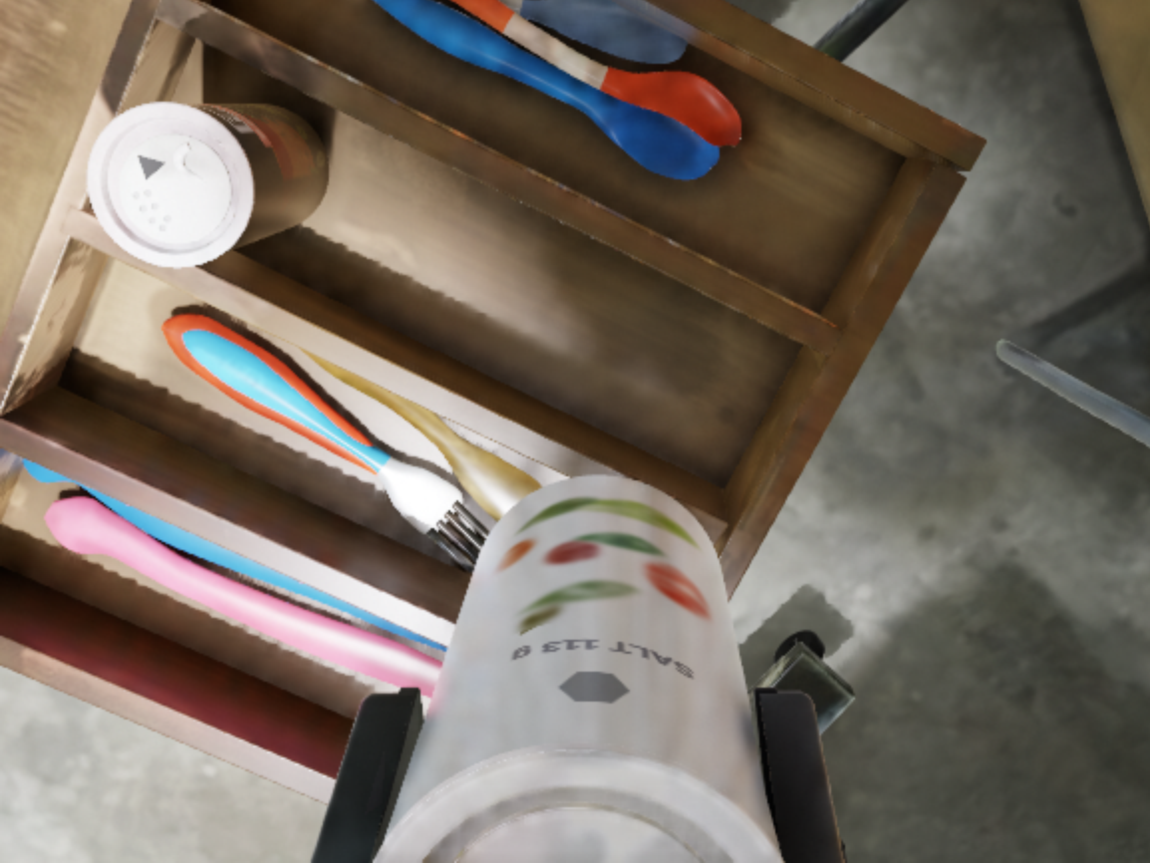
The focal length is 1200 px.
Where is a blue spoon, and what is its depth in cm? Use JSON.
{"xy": [459, 30], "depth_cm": 37.6}
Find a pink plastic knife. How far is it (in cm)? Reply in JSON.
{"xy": [90, 529], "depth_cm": 41.2}
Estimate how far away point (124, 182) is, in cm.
30.9
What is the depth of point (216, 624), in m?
0.428
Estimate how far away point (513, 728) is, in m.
0.115
